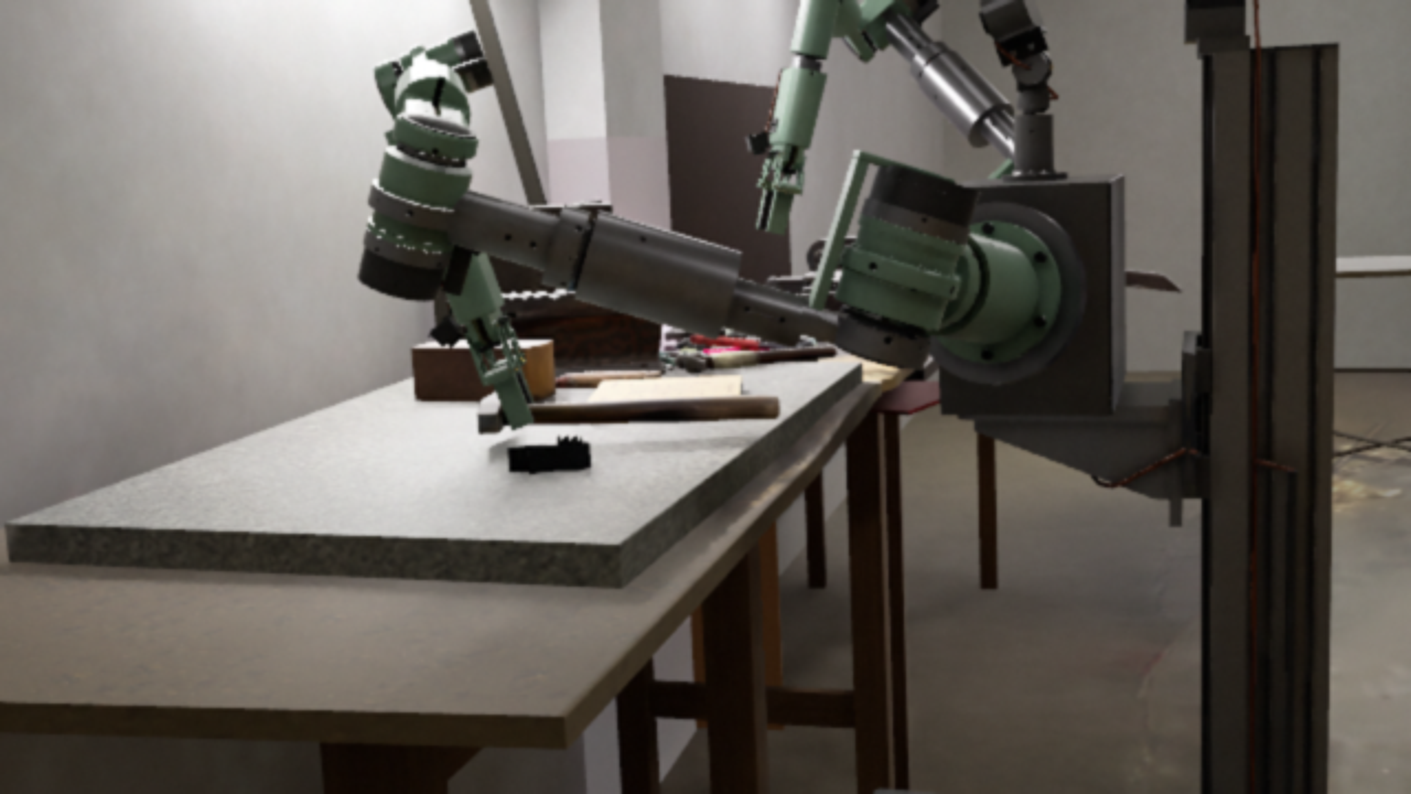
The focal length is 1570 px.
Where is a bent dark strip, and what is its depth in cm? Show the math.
Position in the image: (536, 466)
Endpoints: (529, 459), (590, 453)
Size in the image = sqrt((590 - 529)^2 + (459 - 453)^2) = 61 px
True size: about 5.6 cm
Depth = focal length * true size / size in the image = 1570 * 5.6 / 61 = 144.1 cm
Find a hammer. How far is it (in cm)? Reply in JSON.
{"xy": [572, 417], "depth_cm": 153.7}
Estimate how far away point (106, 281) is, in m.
1.605
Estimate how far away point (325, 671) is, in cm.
99.7
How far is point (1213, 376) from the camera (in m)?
1.531
